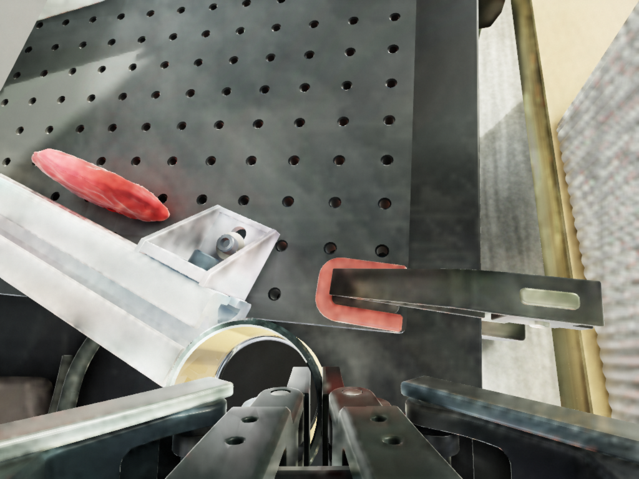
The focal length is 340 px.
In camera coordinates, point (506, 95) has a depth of 104 cm.
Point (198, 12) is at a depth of 25 cm.
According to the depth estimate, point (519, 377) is 81 cm from the camera.
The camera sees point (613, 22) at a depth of 21 cm.
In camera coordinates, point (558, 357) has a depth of 18 cm.
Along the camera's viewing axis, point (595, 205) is 16 cm out.
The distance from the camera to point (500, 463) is 7 cm.
